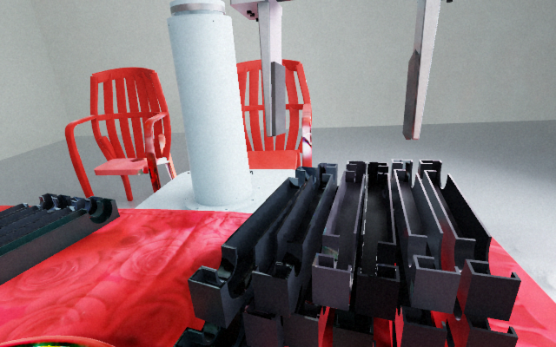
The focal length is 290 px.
What's the depth to the black plastic holder near (x=41, y=243) (millimetres)?

331

The point at (x=213, y=201) farther than the point at (x=266, y=343) by (millimetres)?

639

If I drew a straight line from the point at (x=265, y=279) to the point at (x=277, y=308), how long would it be (millimetres)?

21

Is distance camera to the dark channeled rack near (x=427, y=254) smaller than 500 millimetres? (yes/no)

Yes

How far is the point at (x=265, y=279) from where the picture was taken (millimetres)?

167

